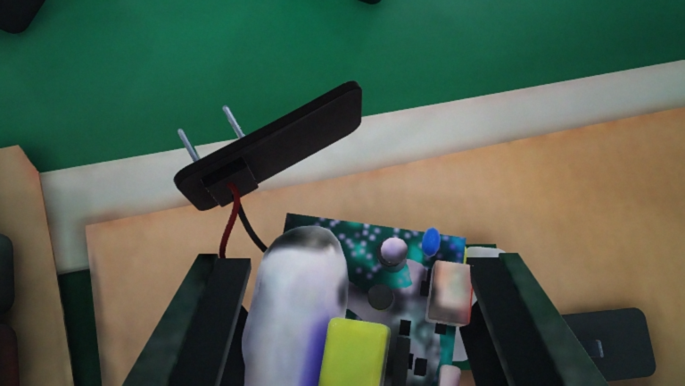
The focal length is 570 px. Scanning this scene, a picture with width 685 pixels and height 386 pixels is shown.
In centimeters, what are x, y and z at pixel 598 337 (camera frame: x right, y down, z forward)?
(10.0, 5.6, 22.4)

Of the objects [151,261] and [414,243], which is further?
[151,261]

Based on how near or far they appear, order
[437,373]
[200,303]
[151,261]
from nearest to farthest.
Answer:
[200,303]
[437,373]
[151,261]

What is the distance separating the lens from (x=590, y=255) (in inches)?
9.36

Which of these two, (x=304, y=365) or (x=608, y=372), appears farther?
(x=608, y=372)

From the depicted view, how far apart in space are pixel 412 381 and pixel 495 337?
0.121 feet

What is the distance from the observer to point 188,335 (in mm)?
104

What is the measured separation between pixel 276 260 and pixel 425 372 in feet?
0.144

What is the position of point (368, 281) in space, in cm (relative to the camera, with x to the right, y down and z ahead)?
(0.7, 2.2, 14.3)

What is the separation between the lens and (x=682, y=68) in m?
0.270

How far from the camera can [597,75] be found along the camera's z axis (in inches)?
10.39

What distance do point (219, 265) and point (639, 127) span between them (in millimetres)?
210

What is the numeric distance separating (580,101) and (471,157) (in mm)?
61

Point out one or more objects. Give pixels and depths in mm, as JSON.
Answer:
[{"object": "circuit board", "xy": [394, 319], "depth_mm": 139}]

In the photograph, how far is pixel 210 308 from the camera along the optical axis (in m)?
0.112

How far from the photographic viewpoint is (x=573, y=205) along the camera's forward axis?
243 millimetres

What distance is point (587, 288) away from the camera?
9.22 inches

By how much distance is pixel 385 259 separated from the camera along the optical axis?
5.11 inches
